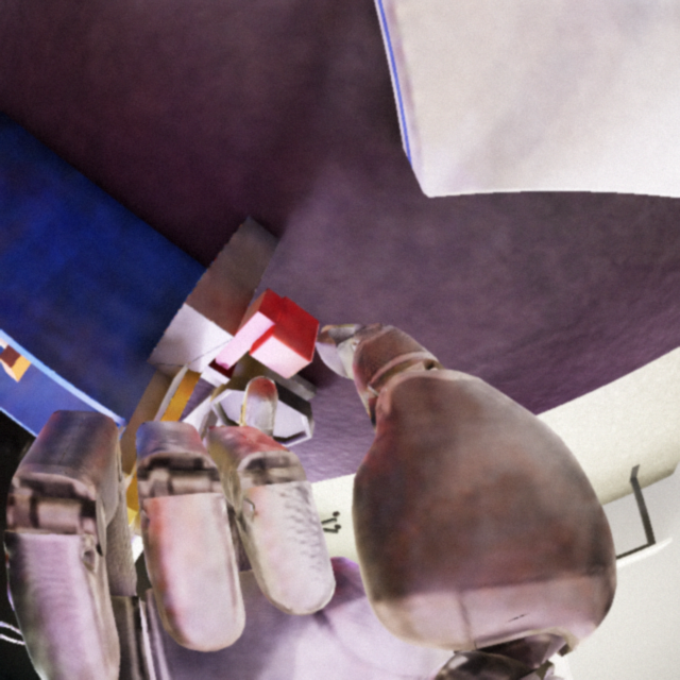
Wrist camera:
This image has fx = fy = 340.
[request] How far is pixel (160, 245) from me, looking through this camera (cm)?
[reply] 18.6
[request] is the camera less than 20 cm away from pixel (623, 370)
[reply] No.
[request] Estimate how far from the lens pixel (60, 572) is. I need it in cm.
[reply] 2.6
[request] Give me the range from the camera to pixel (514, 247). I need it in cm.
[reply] 18.0
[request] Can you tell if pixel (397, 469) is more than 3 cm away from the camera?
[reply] Yes.
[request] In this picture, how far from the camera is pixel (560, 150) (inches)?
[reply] 3.0
